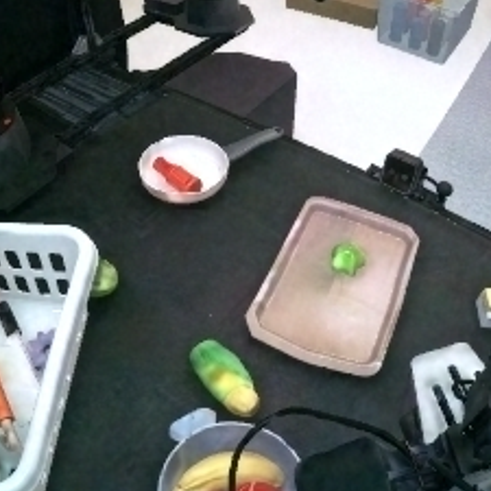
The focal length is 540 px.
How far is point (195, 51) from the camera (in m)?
0.921
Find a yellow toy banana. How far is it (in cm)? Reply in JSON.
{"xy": [197, 483], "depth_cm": 40.8}
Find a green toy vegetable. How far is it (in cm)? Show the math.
Position in the image: (219, 382)
Opposite edges: (211, 393), (241, 363)
Apparent size = √((241 − 211)² + (393 − 363)²) = 42 px
Real size ≈ 4.0 cm
Distance from the camera = focal length × real size ÷ apparent size = 540 × 4.0 ÷ 42 = 51.4 cm
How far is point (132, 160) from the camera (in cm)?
75.4
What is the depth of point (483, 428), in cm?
19.9
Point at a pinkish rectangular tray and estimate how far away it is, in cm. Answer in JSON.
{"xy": [354, 313], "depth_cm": 54.6}
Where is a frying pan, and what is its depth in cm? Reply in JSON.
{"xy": [195, 153], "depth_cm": 74.3}
